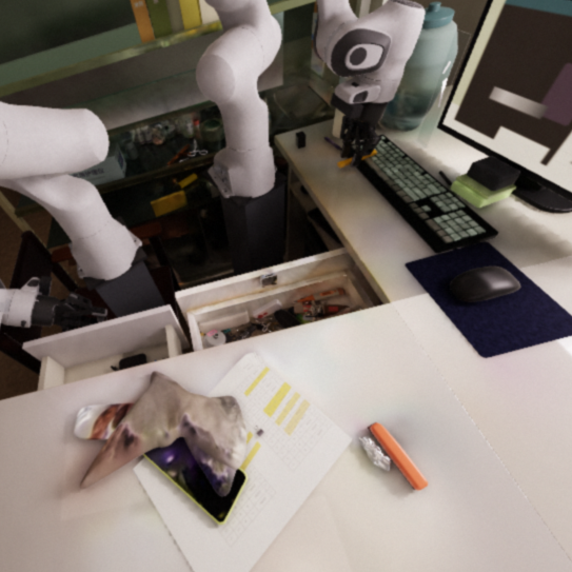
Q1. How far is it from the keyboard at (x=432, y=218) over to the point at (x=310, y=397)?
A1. Roughly 50.2 centimetres.

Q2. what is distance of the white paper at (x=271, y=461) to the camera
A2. Its depth is about 53.6 centimetres.

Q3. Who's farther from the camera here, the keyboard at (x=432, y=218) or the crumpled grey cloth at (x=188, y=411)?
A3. I think the keyboard.

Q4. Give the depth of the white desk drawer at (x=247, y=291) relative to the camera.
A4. Depth: 82.7 centimetres.

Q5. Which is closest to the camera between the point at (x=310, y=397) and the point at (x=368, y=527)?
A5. Should be the point at (x=368, y=527).

